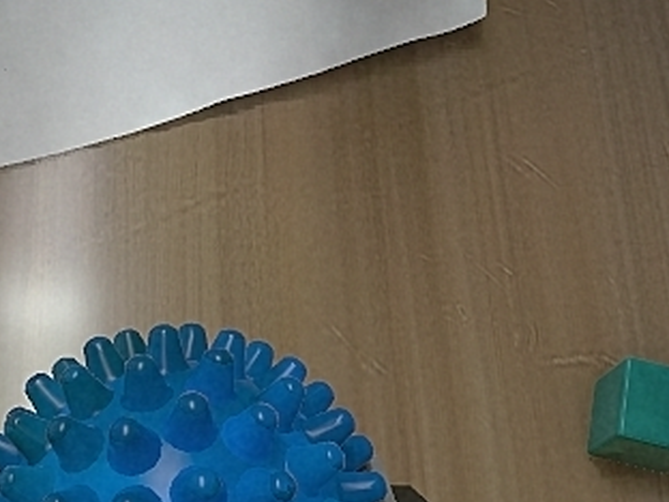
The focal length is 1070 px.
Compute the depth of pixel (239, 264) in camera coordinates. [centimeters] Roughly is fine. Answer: That's 37 centimeters.
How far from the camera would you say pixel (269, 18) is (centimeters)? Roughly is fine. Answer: 41 centimeters from the camera.
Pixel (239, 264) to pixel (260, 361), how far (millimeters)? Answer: Looks like 203 millimeters.
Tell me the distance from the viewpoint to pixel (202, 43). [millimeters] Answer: Pixel (202, 43) sits about 404 millimeters away.
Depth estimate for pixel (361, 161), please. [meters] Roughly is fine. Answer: Roughly 0.40 meters.
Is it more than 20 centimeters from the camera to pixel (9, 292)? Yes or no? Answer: yes
